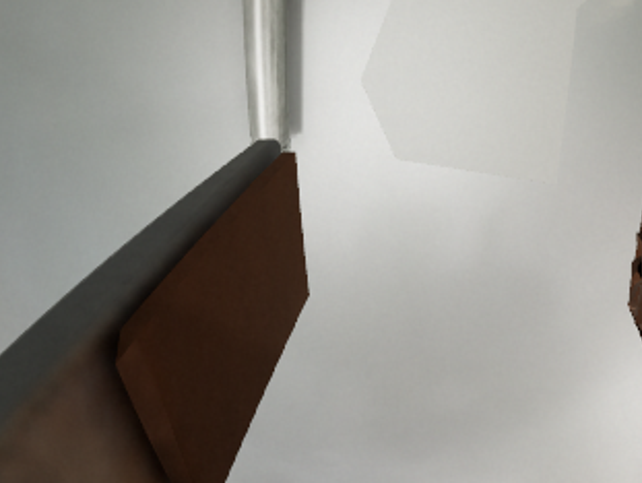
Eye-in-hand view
Compare the depth of pixel 118,281 and pixel 267,91. Which is farther?
Pixel 267,91
Is the camera closer to pixel 248,415 than to pixel 248,67?
Yes
Give an estimate of the distance between pixel 100,323 and pixel 248,415. Report lengths in centimetres.
2.9 cm
Is it the case that pixel 269,73 lies farther from the camera than pixel 100,323?
Yes
Compute the norm of the vector from pixel 118,281 to pixel 248,67. Report lengths in centimetres.
21.5 cm
Calculate the distance from pixel 269,73 to pixel 257,157. Report lengths in centimetres.
18.0 cm
